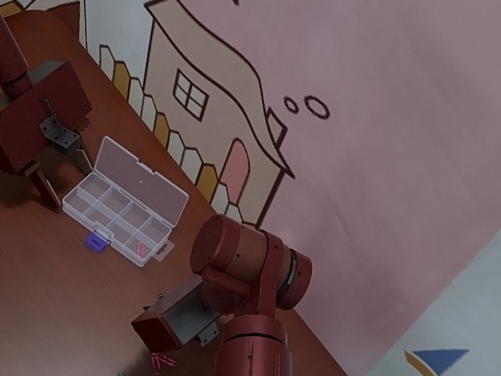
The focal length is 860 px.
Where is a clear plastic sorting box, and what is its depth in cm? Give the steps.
Position in the image: (135, 179)
Edge pixels: (82, 180), (174, 246)
Apparent size = sqrt((174 - 82)^2 + (246 - 180)^2) = 113 px
Real size ≈ 15.4 cm
Depth = focal length * real size / apparent size = 860 * 15.4 / 113 = 117.2 cm
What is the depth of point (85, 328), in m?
1.058
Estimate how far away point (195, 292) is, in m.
0.923
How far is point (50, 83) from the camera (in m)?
1.062
